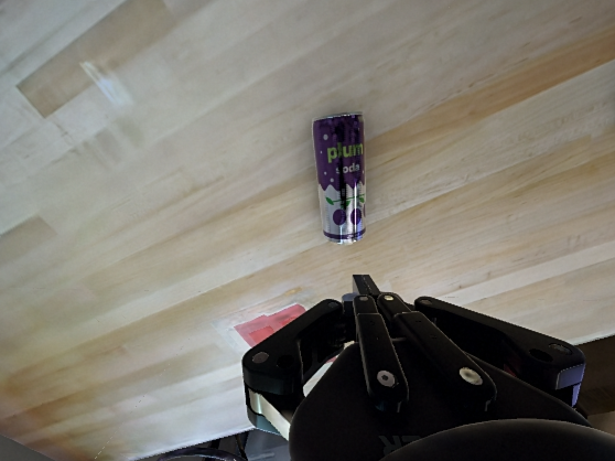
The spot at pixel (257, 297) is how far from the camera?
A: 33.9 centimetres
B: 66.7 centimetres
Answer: A
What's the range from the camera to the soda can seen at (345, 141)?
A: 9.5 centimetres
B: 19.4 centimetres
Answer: B
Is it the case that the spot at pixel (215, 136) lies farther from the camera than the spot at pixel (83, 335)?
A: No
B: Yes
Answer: A
